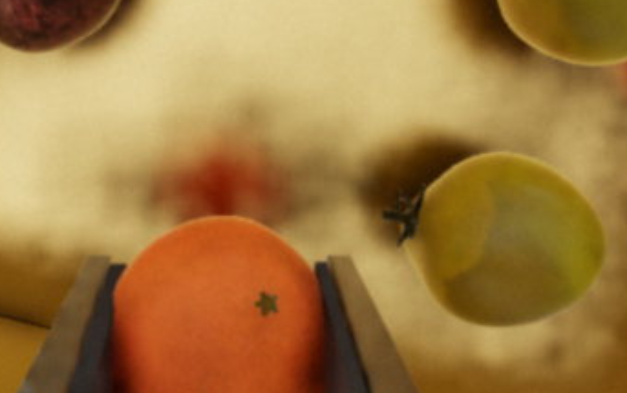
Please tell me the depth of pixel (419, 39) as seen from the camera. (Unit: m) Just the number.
0.131
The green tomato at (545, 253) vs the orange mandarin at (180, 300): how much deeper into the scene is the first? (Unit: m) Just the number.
0.030
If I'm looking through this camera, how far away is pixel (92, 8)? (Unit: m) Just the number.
0.096
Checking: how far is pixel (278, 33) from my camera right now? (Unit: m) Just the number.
0.125
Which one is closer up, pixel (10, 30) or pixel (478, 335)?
pixel (10, 30)
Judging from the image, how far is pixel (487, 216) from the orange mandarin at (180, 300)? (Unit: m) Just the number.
0.062
